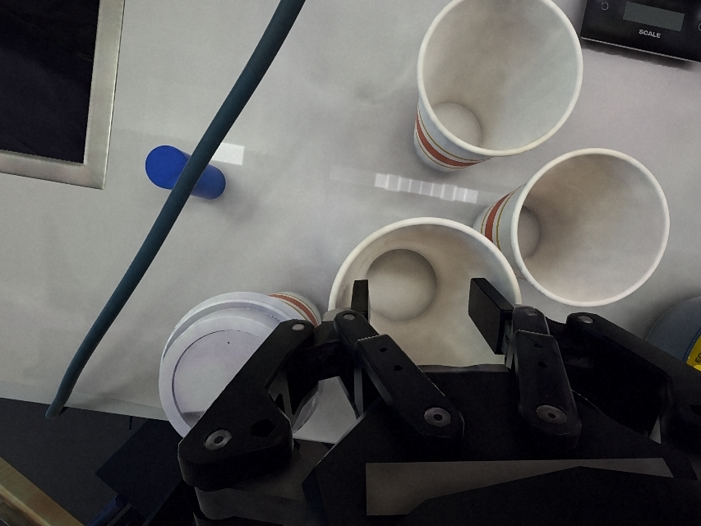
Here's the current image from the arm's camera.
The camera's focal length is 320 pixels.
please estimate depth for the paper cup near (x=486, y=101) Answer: The paper cup near (x=486, y=101) sits about 248mm away.
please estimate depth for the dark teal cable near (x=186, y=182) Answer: The dark teal cable near (x=186, y=182) sits about 179mm away.
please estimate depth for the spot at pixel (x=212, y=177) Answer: The spot at pixel (x=212, y=177) sits about 267mm away.
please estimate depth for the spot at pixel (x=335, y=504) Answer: The spot at pixel (x=335, y=504) sits about 60mm away.
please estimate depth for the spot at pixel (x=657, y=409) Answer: The spot at pixel (x=657, y=409) sits about 92mm away.
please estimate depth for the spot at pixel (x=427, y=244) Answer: The spot at pixel (x=427, y=244) sits about 203mm away.
